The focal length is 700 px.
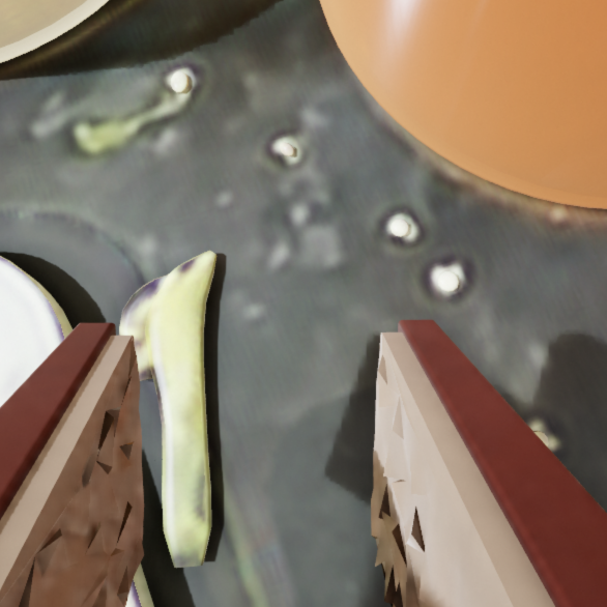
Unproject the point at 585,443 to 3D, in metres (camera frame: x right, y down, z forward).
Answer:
(0.046, 0.022, 0.116)

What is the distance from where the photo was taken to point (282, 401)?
0.378 ft

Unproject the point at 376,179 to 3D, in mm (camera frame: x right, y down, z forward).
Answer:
(13, -22, 124)

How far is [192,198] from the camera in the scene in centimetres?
12.1

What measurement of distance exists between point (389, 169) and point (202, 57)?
0.135ft

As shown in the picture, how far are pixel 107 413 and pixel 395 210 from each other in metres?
0.079

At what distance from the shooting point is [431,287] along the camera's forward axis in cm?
12.0

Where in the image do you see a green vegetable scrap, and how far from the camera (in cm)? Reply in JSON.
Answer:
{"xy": [175, 334], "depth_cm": 11.2}

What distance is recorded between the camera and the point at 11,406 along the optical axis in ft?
0.166

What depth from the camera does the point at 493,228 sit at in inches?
4.85

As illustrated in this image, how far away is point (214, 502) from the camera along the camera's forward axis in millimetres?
112

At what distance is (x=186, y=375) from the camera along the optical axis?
0.111 meters

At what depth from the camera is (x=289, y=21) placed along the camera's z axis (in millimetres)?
130

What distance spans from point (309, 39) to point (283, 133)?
2.0 cm

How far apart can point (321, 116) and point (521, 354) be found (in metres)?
0.055
